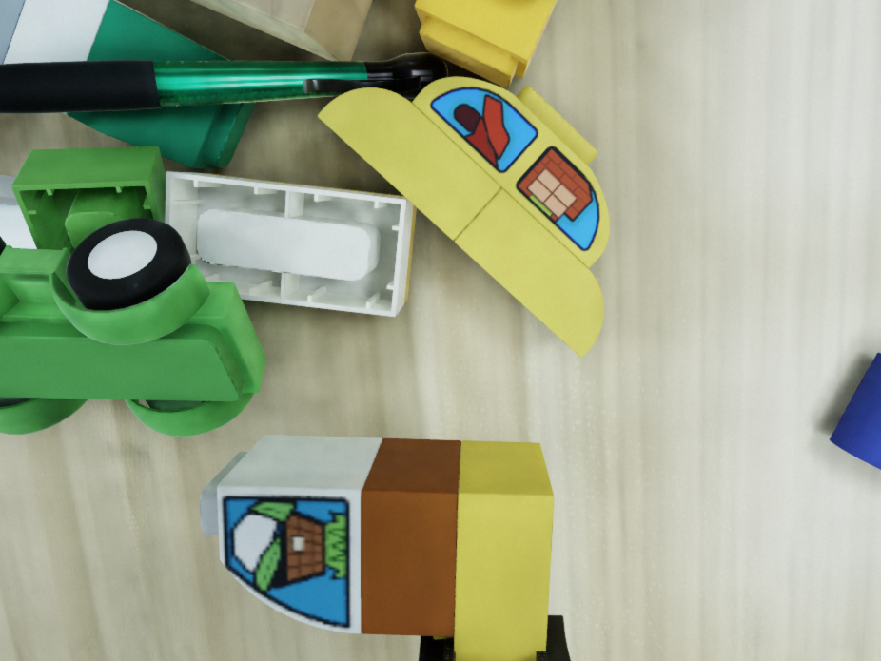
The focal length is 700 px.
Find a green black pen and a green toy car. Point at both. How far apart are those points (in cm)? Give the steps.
Green black pen: pixel (84, 96), depth: about 17.0 cm
Green toy car: pixel (83, 326), depth: about 16.7 cm
Offset across the image: about 5.6 cm
Depth offset = 17.0 - 16.7 = 0.3 cm
Straight-line distance = sqrt(offset across the image^2 + depth offset^2) = sqrt(5.6^2 + 0.3^2) = 5.6 cm
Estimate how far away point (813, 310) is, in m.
0.22
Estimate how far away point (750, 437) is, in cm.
23.1
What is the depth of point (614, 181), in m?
0.21
